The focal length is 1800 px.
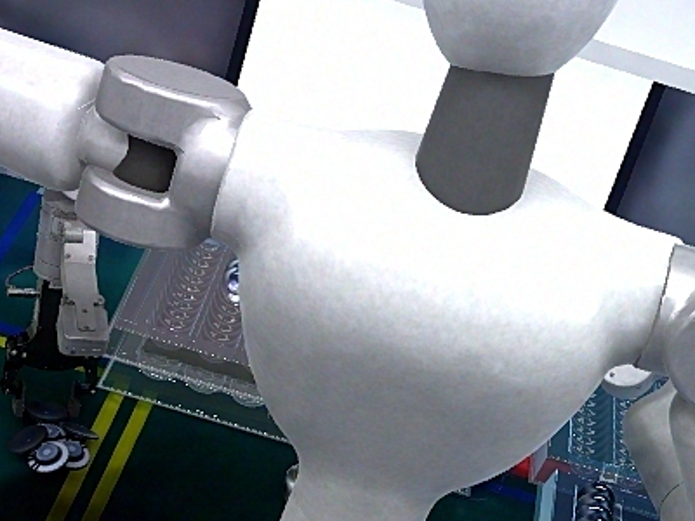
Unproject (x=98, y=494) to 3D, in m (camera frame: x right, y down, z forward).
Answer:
(-0.238, 0.224, 1.733)

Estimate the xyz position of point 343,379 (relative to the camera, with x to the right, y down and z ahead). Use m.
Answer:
(-0.003, 0.085, 1.281)

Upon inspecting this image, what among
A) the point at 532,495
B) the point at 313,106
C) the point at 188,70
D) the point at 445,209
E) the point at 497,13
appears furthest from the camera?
the point at 313,106

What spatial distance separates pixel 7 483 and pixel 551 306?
0.682 meters

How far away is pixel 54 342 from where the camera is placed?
1760 millimetres

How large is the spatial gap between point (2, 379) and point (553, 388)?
2.307 ft

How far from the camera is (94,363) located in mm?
1787

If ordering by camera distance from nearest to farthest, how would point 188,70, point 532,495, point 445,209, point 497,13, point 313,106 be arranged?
point 497,13, point 445,209, point 188,70, point 532,495, point 313,106

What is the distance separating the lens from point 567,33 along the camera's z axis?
1200 mm

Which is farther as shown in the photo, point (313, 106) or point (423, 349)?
point (313, 106)

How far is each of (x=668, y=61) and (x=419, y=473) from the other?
0.500 metres

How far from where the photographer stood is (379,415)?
1.300m

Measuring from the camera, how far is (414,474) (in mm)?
1359

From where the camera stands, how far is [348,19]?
1.975 meters

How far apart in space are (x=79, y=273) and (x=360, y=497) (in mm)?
418

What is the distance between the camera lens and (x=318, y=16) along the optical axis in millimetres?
1978

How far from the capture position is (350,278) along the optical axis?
48.82 inches

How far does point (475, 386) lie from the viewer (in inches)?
49.55

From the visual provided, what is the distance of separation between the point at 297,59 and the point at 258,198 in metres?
0.754

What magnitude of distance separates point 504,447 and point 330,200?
0.228 metres

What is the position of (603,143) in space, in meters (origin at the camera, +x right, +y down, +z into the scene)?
(0.286, -0.131, 1.999)

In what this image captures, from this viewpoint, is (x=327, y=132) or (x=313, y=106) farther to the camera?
(x=313, y=106)
